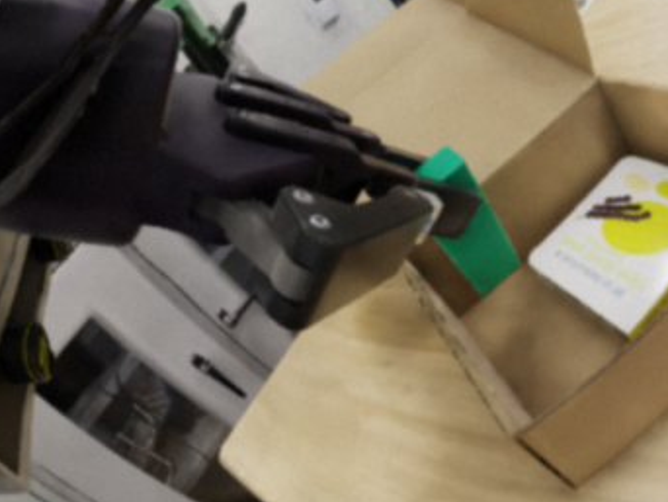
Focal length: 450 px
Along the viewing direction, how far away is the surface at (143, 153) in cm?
9.7

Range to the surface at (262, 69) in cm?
90.7

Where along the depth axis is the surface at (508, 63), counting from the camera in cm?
27.5

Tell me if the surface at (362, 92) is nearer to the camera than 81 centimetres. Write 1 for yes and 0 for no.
1

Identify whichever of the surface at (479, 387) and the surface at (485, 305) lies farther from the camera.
surface at (485, 305)

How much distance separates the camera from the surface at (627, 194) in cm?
22.5

